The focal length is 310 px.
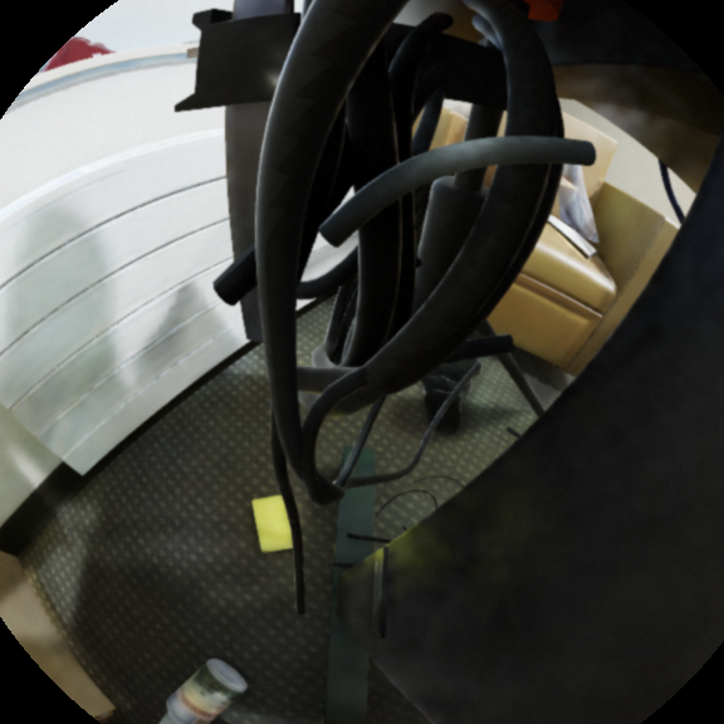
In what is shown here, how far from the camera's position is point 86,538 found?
1.374 ft

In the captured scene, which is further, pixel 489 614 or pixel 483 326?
pixel 483 326

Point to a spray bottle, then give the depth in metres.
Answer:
(223,683), 0.267 metres

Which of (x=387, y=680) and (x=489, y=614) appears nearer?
(x=489, y=614)

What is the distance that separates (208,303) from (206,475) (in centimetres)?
38.3

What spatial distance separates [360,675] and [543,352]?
97.3cm

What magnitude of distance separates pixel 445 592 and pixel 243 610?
60.3 centimetres

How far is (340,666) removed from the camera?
1.088 feet

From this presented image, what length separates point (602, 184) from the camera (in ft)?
2.704

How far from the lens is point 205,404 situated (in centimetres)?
72.7

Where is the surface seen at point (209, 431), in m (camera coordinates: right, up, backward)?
(-0.376, -0.169, -0.678)

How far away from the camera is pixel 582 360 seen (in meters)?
0.802

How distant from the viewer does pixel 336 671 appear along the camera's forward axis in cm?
32.4

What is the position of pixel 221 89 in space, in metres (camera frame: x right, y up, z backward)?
(-0.046, 0.088, -0.064)

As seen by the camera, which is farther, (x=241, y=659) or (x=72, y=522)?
(x=72, y=522)

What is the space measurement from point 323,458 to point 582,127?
1474mm

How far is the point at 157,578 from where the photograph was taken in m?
0.422

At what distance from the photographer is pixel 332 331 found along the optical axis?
184 mm
